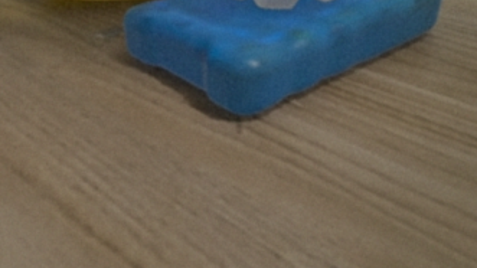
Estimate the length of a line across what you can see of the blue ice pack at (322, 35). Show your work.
True span ≈ 13.3 cm
Opposite edges: (139, 59), (436, 21)
Span in the image = √((436 - 139)² + (59 - 21)²) = 299 px
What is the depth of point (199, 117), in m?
0.19
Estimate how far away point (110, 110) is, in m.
0.20
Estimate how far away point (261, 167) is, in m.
0.16
